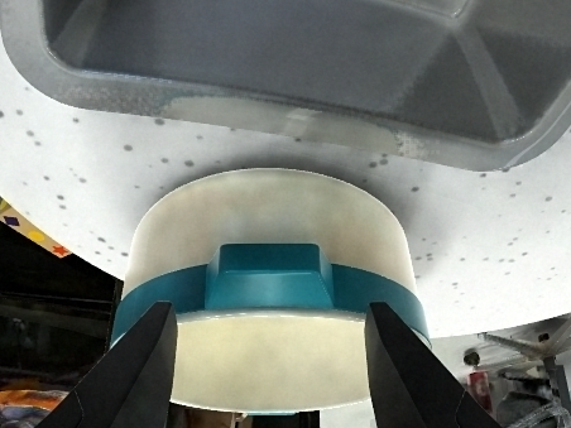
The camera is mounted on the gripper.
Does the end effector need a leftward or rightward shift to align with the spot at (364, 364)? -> From what I can see, right.
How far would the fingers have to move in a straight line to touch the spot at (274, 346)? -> That's about 14.1 centimeters.
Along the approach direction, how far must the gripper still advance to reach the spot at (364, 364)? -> 6.7 centimeters forward.
